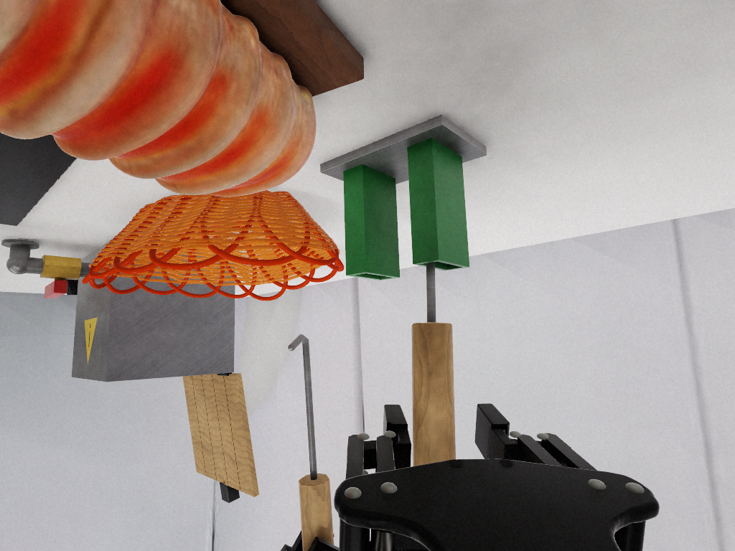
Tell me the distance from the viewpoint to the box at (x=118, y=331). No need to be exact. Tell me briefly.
Somewhere near 37 centimeters.
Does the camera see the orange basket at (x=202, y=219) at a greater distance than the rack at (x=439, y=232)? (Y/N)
Y
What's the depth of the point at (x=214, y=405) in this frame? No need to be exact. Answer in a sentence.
The point at (x=214, y=405) sits about 47 centimeters away.
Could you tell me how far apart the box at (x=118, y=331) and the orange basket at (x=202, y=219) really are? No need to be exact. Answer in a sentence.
It comes to 19 centimeters.
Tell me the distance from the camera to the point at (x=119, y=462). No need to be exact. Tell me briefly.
82 centimeters or so.
